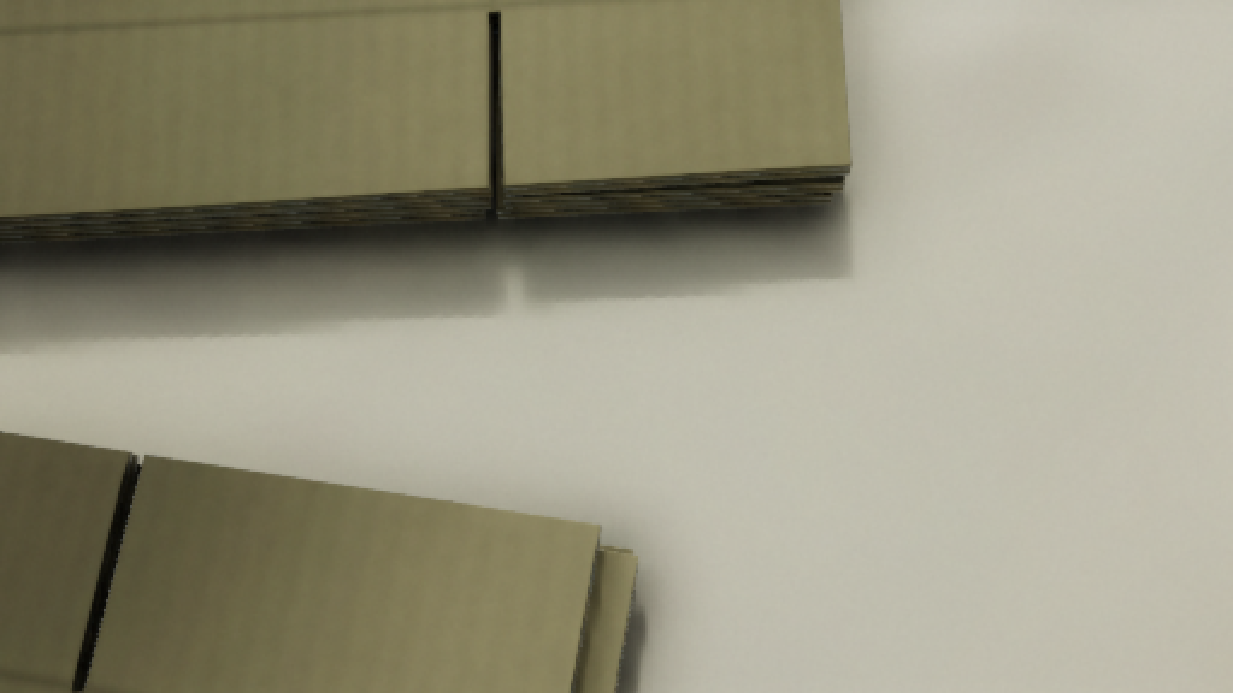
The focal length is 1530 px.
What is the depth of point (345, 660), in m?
0.311
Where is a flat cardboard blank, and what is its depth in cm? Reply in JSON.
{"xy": [754, 191], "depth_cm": 34.4}
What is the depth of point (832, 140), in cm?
33.4
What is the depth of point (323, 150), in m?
0.340
